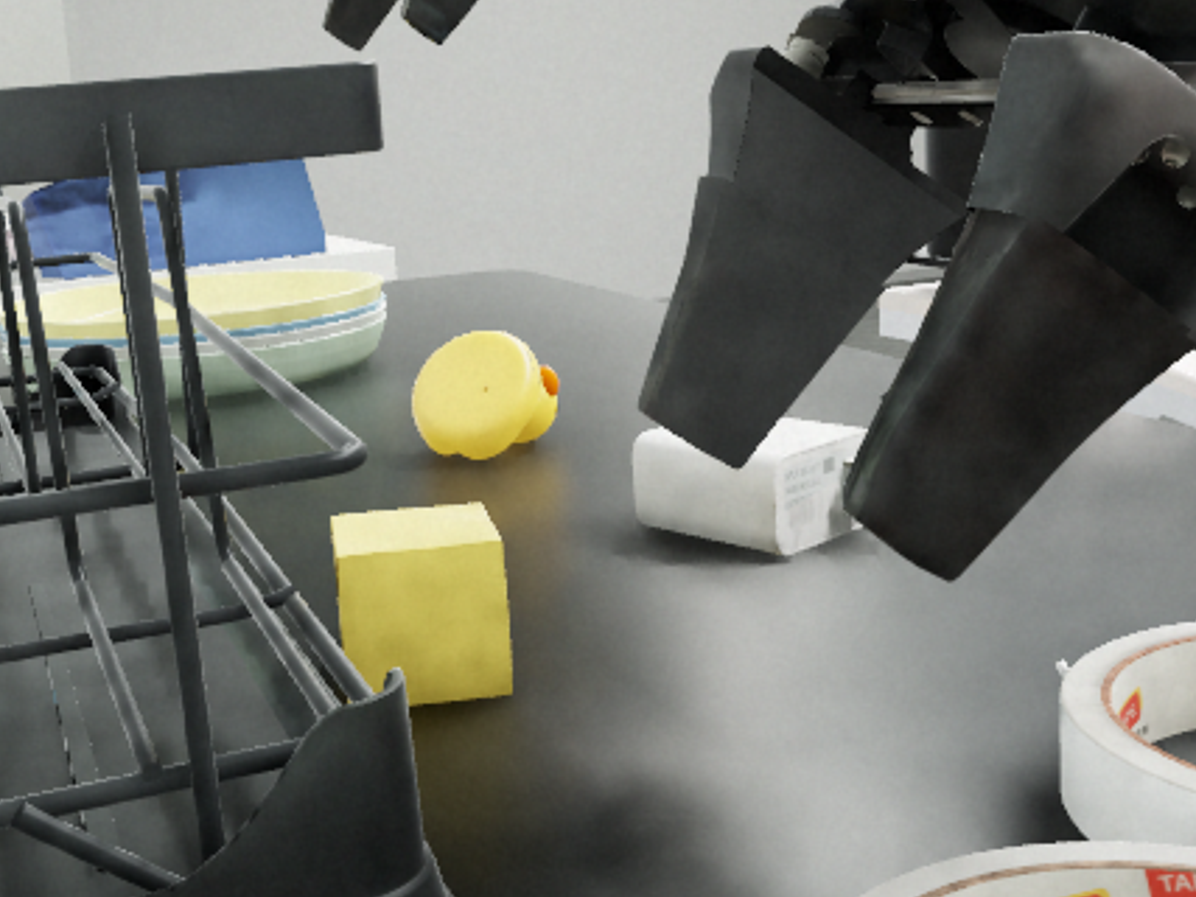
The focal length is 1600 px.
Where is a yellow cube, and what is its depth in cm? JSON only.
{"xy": [401, 592], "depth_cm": 33.0}
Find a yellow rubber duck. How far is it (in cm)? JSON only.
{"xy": [452, 405], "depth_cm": 55.4}
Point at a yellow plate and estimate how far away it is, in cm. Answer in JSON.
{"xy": [275, 295], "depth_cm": 85.3}
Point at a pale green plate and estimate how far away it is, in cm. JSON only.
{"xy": [343, 351], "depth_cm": 72.8}
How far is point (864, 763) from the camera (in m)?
0.29
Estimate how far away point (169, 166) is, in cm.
21.1
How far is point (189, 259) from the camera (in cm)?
129.5
